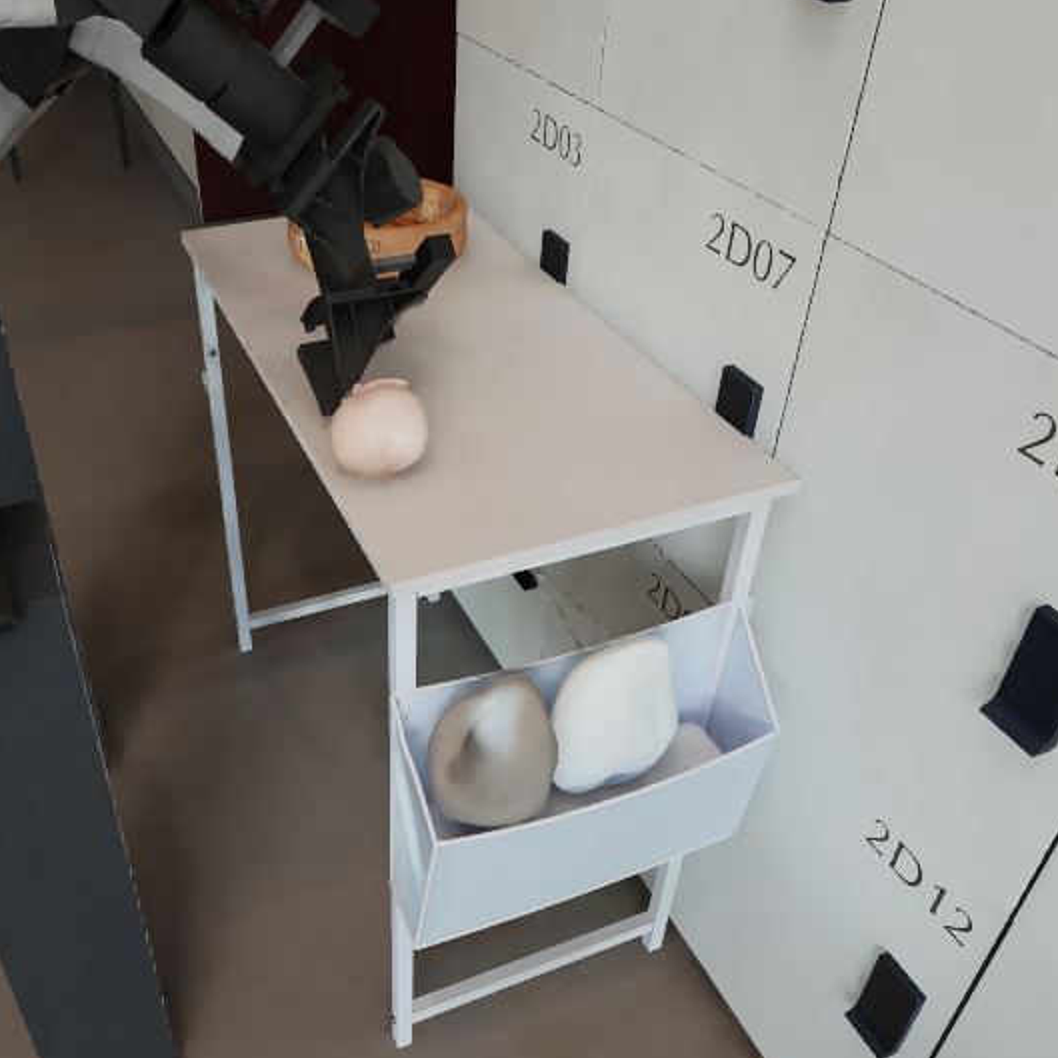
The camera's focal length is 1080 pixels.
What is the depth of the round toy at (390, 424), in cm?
96.0
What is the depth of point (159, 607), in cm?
199.7
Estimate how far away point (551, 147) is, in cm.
129.2
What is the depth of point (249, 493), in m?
2.29
